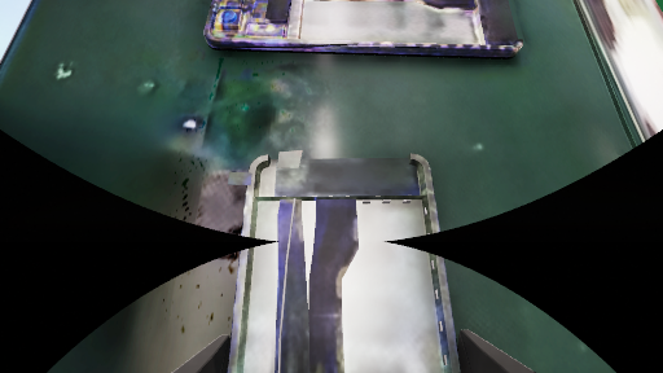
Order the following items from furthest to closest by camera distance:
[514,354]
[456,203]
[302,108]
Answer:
[302,108] > [456,203] > [514,354]

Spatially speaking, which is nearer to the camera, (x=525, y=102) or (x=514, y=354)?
(x=514, y=354)

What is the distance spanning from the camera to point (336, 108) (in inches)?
7.05

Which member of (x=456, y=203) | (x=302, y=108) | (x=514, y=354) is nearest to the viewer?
(x=514, y=354)

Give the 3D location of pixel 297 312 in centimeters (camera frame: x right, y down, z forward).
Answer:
(-1.2, 4.4, 13.0)

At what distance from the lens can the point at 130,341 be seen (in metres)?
0.133

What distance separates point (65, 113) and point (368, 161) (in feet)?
0.480

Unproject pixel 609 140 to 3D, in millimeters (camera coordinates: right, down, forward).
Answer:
(128, -21, 171)

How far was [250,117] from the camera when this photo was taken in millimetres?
177

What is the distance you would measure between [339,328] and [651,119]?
0.174m

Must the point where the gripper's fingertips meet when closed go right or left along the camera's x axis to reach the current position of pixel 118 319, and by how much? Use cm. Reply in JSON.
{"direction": "left", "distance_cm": 8.2}

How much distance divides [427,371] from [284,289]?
55mm

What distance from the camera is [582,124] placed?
17.5 centimetres

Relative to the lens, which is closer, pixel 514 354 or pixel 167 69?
pixel 514 354

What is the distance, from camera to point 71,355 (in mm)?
131

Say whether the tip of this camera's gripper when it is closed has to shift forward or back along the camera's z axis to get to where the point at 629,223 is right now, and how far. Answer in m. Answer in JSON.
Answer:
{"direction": "back", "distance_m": 0.107}

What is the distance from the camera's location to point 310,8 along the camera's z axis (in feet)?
0.669

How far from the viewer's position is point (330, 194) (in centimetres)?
15.0

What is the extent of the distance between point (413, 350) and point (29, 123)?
19.6 cm

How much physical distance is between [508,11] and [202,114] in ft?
0.563

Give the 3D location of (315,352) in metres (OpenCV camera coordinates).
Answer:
(-0.005, 0.056, 0.124)

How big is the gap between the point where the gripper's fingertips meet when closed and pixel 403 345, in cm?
2.0

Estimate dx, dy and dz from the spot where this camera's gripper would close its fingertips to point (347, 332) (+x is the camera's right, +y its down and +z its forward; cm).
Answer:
(0.2, -0.4, 0.4)

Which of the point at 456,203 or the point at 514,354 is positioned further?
the point at 456,203

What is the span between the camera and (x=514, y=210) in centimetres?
1.6

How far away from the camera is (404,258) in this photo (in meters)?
0.139

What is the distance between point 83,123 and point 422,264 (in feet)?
0.545
